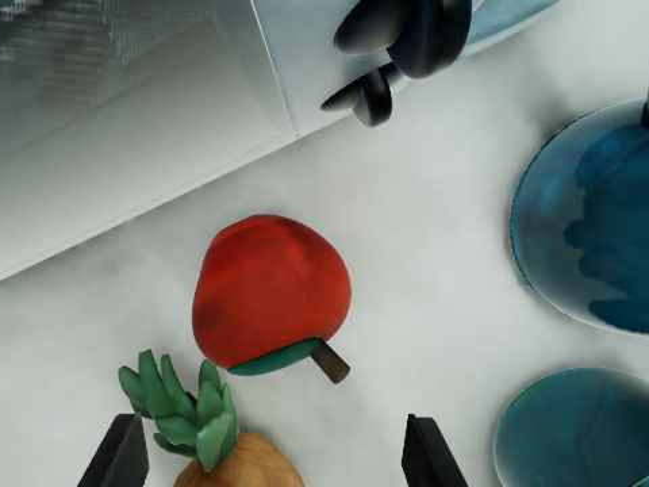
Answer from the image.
the pineapple plushie at x=214, y=453 vs the red toy fruit at x=242, y=322 farther: the pineapple plushie
depth at the spot at pixel x=418, y=420: 116 millimeters
true distance the teal kettle at x=587, y=260 to the red toy fruit at x=242, y=322: 159 millimeters
greater camera distance (the teal kettle at x=587, y=260, the spot at pixel x=433, y=252): the spot at pixel x=433, y=252
the spot at pixel x=271, y=309 camera range: 150 millimeters
the spot at pixel x=257, y=295 distance from lens: 150 millimeters
estimated depth of the spot at pixel x=632, y=403: 192 millimeters
camera depth of the spot at pixel x=625, y=277: 172 millimeters
